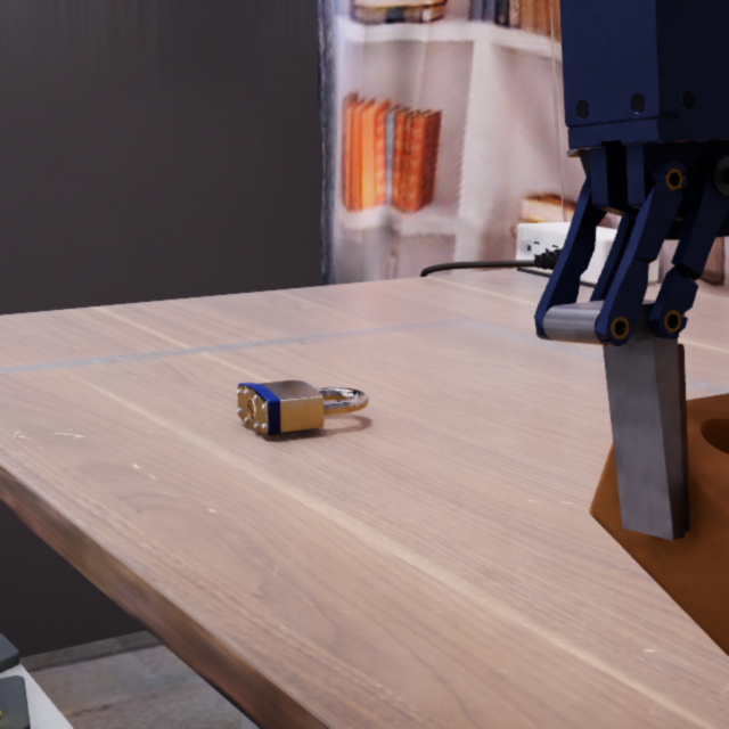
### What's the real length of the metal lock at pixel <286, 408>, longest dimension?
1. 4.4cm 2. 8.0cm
2

